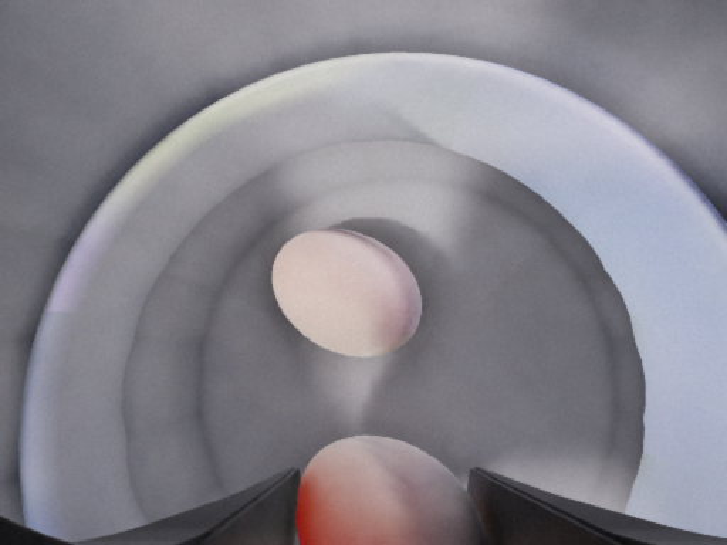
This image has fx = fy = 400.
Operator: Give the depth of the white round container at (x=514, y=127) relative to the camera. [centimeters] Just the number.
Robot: 12.8
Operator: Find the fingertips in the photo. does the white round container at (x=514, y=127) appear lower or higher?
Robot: higher
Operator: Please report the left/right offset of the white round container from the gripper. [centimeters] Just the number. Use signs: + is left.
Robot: -4.3
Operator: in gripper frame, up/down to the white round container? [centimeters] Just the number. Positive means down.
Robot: -9.1
